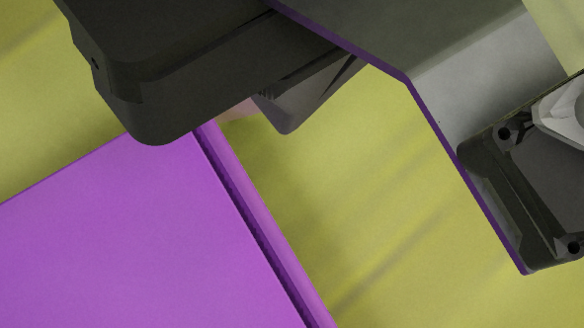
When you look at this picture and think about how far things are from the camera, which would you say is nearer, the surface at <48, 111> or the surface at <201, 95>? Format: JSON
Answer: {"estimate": "surface at <201, 95>"}
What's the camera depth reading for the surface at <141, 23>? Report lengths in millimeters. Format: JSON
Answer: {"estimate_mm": 299}
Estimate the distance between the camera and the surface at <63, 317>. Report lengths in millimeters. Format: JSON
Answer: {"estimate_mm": 413}
